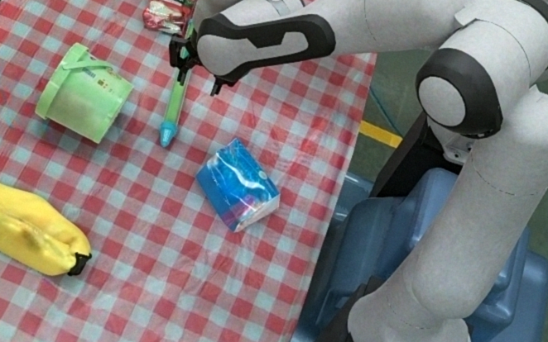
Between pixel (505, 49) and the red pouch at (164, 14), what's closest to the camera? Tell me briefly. Pixel (505, 49), I think.
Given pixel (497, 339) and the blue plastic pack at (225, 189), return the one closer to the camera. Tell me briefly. The blue plastic pack at (225, 189), I think.
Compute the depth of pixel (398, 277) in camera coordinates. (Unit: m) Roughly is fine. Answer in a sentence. It's 1.6 meters away.
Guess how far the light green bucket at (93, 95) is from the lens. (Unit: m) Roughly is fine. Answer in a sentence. The camera is 1.7 meters from the light green bucket at (93, 95).
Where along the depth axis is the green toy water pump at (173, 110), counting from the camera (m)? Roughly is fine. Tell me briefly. About 1.8 meters from the camera.
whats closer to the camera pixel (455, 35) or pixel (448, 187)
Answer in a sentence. Pixel (455, 35) is nearer.
